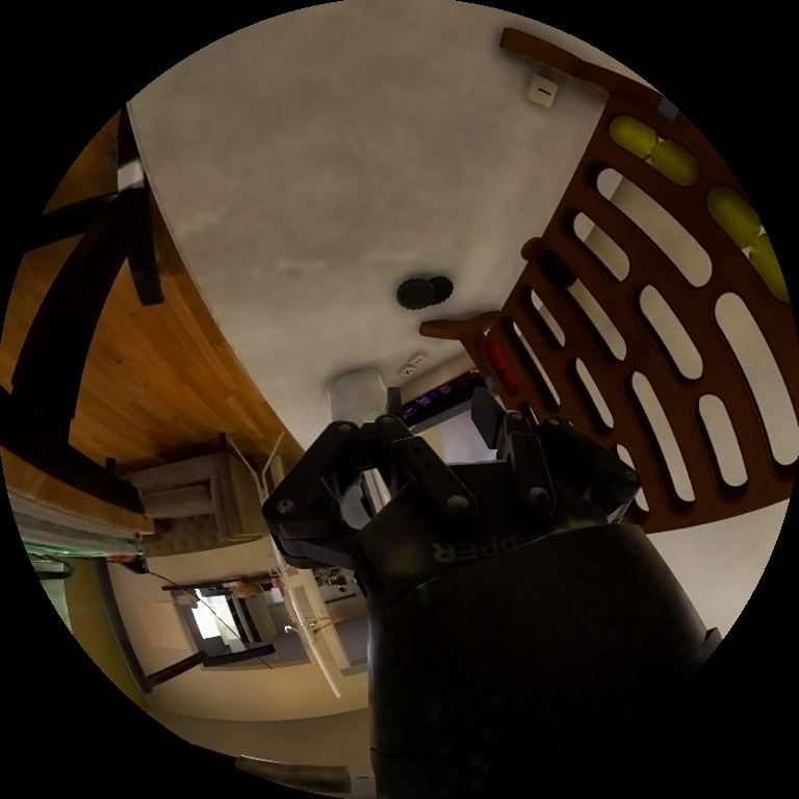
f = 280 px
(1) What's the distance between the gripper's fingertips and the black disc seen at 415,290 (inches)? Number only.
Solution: 4.0
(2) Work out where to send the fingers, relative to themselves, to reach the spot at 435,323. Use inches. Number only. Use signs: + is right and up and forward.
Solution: 0.9, 1.1, 4.9
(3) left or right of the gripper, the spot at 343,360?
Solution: left
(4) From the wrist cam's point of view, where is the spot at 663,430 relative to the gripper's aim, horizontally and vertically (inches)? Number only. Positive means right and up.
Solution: 11.5, -2.1
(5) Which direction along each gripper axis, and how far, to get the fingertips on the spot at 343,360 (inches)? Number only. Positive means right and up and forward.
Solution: -2.9, -0.4, 5.1
